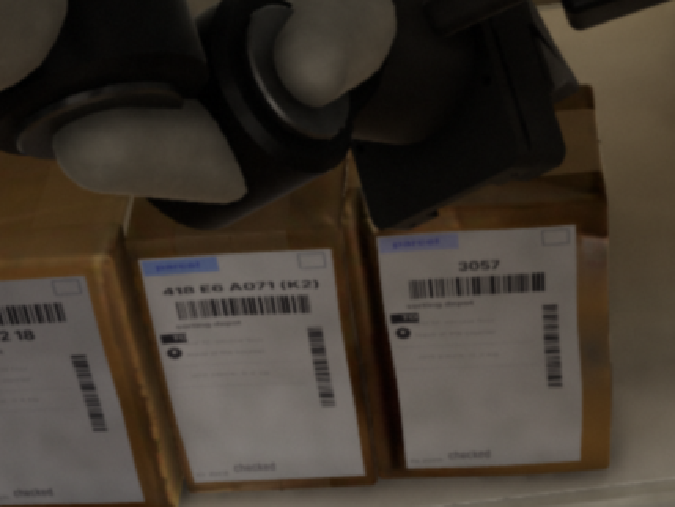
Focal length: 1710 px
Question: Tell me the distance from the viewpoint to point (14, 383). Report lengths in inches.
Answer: Close to 28 inches.

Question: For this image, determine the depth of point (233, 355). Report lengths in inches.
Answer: About 27 inches.

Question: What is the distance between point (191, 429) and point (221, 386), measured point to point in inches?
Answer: Somewhere around 1 inch.

